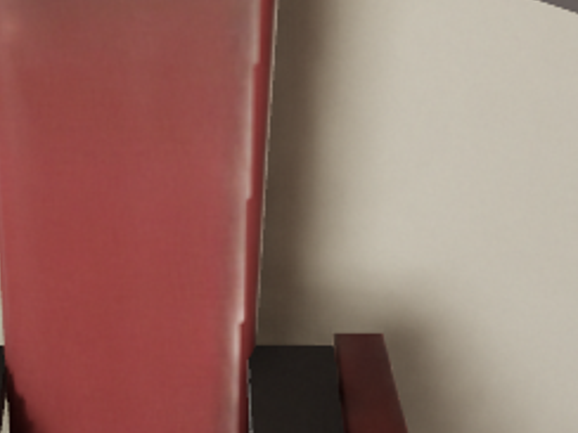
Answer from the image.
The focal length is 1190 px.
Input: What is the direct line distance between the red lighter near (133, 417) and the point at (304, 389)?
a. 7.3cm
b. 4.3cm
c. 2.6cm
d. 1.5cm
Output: d. 1.5cm
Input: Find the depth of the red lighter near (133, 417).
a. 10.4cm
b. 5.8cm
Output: a. 10.4cm
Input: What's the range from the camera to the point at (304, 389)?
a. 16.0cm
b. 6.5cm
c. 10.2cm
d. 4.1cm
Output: c. 10.2cm
